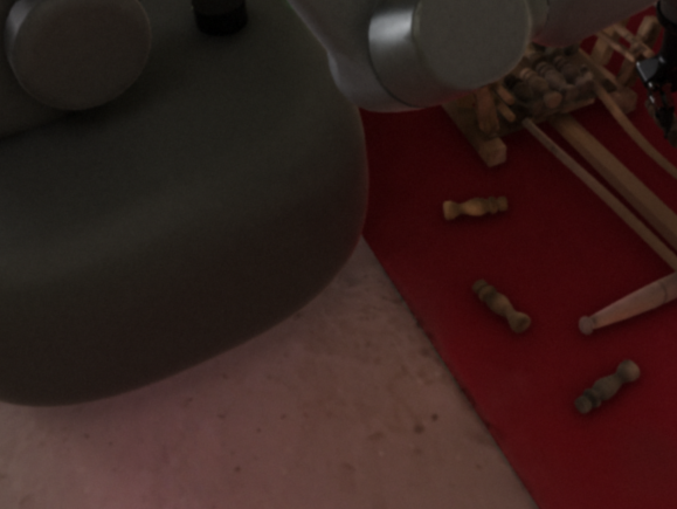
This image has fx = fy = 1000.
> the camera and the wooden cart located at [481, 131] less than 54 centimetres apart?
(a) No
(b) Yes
(a) No
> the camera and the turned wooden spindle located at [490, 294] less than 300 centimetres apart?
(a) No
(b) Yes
(b) Yes
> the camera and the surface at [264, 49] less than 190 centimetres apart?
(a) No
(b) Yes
(b) Yes
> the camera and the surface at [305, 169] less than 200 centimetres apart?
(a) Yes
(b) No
(a) Yes
